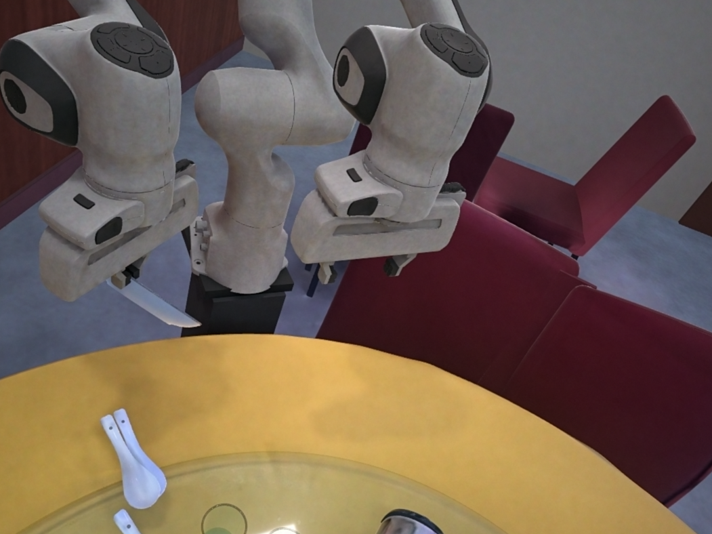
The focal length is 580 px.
straight-line distance the white spoon near (139, 491) to the surface at (249, 239): 17.1 in
the white spoon near (139, 491) camera distance: 27.2 in
the surface at (24, 62) camera depth: 19.6 in
lens-to-surface at (35, 44) distance: 19.8 in
distance between the surface at (24, 62) and the surface at (35, 44): 0.8 in
z offset the surface at (229, 267) from the surface at (114, 63): 21.4 in
